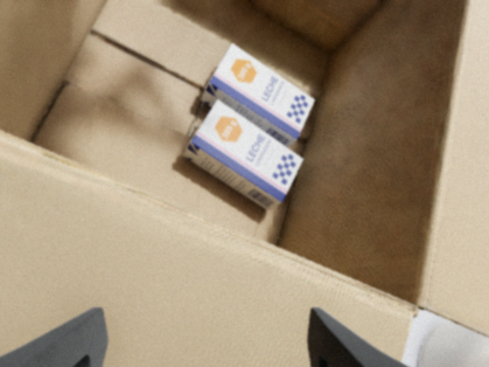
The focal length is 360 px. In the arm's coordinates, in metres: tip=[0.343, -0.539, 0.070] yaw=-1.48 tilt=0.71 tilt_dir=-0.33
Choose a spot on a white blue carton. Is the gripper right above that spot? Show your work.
White blue carton: pixel (224, 136)
Spot straight below the gripper: (177, 315)
Gap right in the image ~ 0.079 m
Gap up in the image ~ 0.173 m
Image right, in the arm's axes = (cos(yaw), sin(yaw)) = (cos(-1.48), sin(-1.48)) = (0.091, -0.996)
Image up, in the arm's axes = (-sin(yaw), cos(yaw)) = (0.996, 0.091)
Move = gap right * image right + gap up * image up = 0.079 * (0.091, -0.996) + 0.173 * (0.996, 0.091) = (0.179, -0.063) m
New position = tip + move = (0.343, -0.539) + (0.179, -0.063) = (0.522, -0.602) m
Distance to move = sqrt(0.179**2 + (-0.063)**2) = 0.190 m
Lined up (within 0.02 m)? 0.190 >= 0.02, so no
